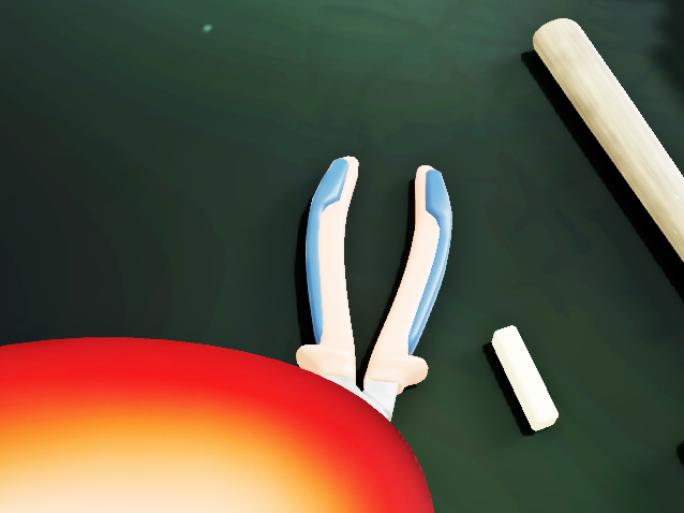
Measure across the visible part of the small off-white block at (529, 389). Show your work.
Actual size ~ 4.0 cm
Edges: (499, 329), (547, 425)
Size in pixels = sqrt((547 - 499)**2 + (425 - 329)**2) = 107 px
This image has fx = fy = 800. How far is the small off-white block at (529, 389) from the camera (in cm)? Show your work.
Distance = focal length * actual size / size in pixels = 800 * 4.0 / 107 = 29.9 cm
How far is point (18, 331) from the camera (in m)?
0.307
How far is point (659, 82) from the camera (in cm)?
41.2
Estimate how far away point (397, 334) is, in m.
0.302
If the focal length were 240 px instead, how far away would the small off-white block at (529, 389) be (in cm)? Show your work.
Distance = focal length * actual size / size in pixels = 240 * 4.0 / 107 = 9.0 cm
